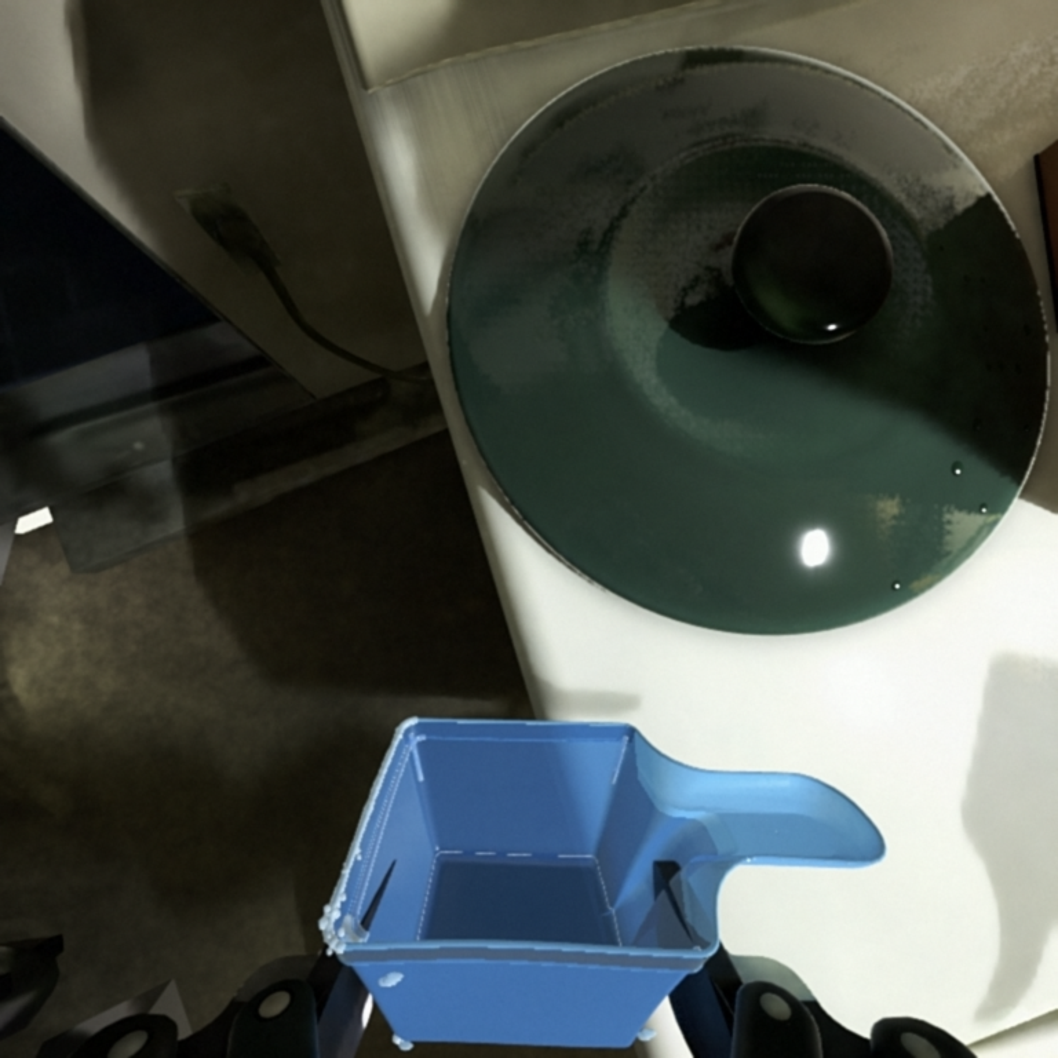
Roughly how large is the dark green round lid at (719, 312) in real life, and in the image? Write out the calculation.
Actual size ≈ 24.1 cm
Opposite edges: (527, 121), (968, 561)
Size in the image = √((968 − 527)² + (561 − 121)²) = 623 px
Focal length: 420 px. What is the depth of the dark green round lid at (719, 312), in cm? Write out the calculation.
Depth = focal length × actual size / size in the image = 420 × 24.1 / 623 = 16.2 cm
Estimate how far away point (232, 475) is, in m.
1.024
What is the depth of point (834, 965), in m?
0.150
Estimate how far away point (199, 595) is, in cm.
105.5
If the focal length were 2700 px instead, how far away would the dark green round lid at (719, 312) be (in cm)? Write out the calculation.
Depth = focal length × actual size / size in the image = 2700 × 24.1 / 623 = 104.4 cm
